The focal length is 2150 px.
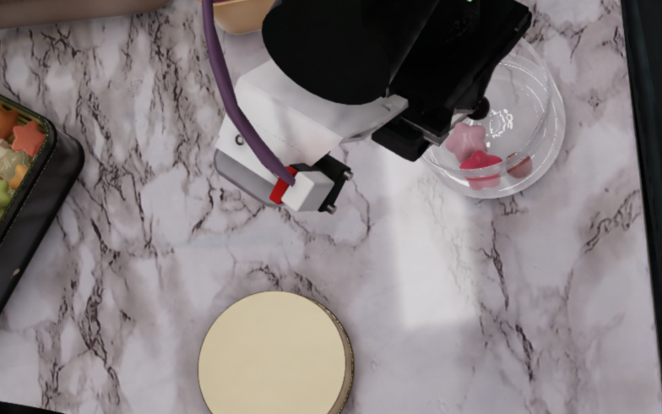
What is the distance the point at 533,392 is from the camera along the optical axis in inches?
44.33

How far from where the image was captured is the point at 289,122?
0.933 m

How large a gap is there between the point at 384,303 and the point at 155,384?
134 mm

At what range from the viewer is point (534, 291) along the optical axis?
1.138 m

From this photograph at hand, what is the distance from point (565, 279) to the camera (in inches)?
44.70

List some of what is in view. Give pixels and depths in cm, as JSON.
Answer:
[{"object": "gold round lid", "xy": [265, 378], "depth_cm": 114.6}]

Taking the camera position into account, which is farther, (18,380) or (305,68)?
(18,380)

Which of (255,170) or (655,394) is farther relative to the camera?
(655,394)

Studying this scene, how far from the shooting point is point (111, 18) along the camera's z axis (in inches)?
48.45

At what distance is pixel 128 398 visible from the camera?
3.862 ft

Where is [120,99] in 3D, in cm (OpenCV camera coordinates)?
(-11.9, -6.1, 121.8)

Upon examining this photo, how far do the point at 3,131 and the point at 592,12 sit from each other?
0.336m

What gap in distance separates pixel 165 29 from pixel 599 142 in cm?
25.7

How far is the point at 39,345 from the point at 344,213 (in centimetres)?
18.6

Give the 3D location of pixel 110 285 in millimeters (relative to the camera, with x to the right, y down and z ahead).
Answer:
(-122, 43, 1194)

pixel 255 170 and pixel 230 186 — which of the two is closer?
pixel 255 170

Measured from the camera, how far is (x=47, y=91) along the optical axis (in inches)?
48.41

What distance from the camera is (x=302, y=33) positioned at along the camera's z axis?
85.9 cm
